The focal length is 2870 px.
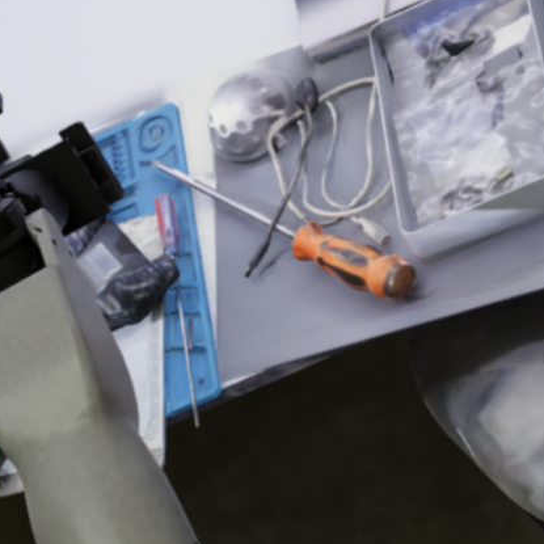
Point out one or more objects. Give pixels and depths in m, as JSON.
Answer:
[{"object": "red handled screwdriver", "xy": [163, 218], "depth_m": 2.397}, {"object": "dark grey cable", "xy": [304, 91], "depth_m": 2.383}, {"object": "white cord", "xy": [362, 209], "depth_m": 2.309}, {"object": "orange large screwdriver", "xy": [374, 266], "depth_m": 2.245}]

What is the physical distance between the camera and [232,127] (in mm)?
2386

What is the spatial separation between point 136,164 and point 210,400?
248 mm

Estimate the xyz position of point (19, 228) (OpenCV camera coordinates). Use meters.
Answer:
(-0.179, -0.031, 2.034)

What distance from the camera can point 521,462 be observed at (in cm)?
240.2

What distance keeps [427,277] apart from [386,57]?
0.707ft

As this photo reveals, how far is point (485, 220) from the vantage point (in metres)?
2.23

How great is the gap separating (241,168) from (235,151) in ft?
0.06

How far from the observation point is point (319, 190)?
2.36m

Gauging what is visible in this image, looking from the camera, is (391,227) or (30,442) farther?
(391,227)

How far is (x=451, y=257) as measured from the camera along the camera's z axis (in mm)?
2261

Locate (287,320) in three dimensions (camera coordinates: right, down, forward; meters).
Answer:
(0.013, 0.039, 2.312)

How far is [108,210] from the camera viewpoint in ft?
7.11

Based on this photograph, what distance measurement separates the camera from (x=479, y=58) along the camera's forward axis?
2301 millimetres

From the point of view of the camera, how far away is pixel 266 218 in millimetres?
2344

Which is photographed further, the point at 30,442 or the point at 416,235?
the point at 416,235

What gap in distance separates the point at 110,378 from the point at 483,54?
486mm
